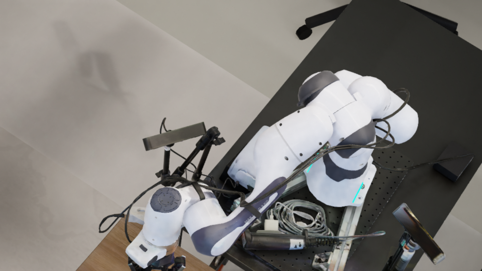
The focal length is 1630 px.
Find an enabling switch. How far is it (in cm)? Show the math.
Position in the image: (270, 238)
Endpoints: (242, 239), (339, 239)
Apparent span = 339 - 242 = 97 px
True span: about 26.0 cm
Distance = focal length * true span / apparent span = 1630 * 26.0 / 97 = 436.9 cm
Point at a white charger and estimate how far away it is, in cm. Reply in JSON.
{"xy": [275, 223], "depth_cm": 428.4}
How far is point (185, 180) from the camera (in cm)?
377.5
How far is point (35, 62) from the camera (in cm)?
543.1
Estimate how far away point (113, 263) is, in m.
4.118
